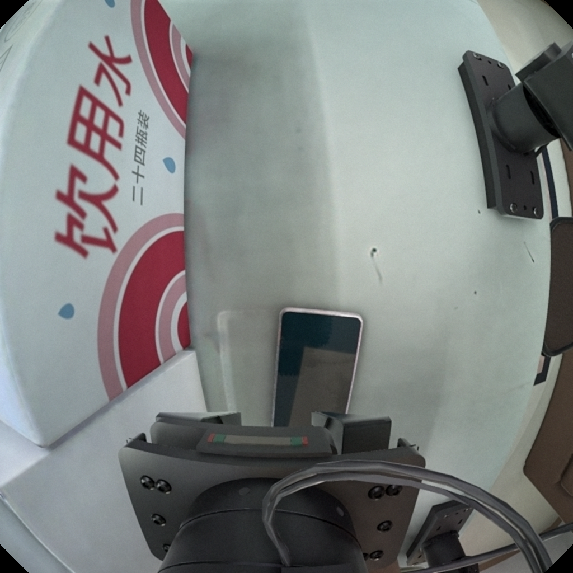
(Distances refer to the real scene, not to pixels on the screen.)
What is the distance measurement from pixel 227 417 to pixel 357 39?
36.9 cm

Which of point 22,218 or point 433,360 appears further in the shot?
point 433,360

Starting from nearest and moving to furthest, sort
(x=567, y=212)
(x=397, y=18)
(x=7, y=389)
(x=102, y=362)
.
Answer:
(x=7, y=389) → (x=102, y=362) → (x=397, y=18) → (x=567, y=212)

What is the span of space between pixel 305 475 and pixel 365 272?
0.698 feet

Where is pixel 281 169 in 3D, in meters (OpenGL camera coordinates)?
(-0.005, 0.106, -0.226)

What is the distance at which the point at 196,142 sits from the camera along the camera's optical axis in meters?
0.227

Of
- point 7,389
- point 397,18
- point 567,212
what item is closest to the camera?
point 7,389

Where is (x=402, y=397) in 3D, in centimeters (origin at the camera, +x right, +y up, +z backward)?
(12.2, -11.7, -24.4)

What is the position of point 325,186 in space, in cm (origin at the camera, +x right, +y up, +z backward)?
(3.5, 9.0, -22.5)

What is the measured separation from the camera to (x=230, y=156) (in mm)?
227

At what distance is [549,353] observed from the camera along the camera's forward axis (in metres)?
0.404

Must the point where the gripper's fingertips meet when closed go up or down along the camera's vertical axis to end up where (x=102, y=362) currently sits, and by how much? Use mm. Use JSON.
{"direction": "up", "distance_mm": 47}

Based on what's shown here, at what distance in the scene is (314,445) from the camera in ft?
0.245

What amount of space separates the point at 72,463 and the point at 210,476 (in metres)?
0.103

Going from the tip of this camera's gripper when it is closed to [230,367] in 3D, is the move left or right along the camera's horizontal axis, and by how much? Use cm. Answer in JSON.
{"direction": "left", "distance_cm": 5.0}

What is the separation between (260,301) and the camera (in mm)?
242

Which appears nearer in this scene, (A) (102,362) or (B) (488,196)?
(A) (102,362)

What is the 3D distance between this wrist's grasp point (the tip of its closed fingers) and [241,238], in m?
0.159

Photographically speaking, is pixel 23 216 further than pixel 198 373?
No

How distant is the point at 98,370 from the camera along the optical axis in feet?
0.396

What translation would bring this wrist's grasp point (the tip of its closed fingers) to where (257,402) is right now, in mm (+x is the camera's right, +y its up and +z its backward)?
(-24, -28, -94)

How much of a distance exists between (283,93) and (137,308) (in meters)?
0.236

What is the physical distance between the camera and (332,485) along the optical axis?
64mm

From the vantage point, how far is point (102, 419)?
0.392 ft

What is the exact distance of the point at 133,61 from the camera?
4.82 inches

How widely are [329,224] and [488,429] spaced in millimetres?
334

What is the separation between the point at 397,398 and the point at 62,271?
0.298 metres
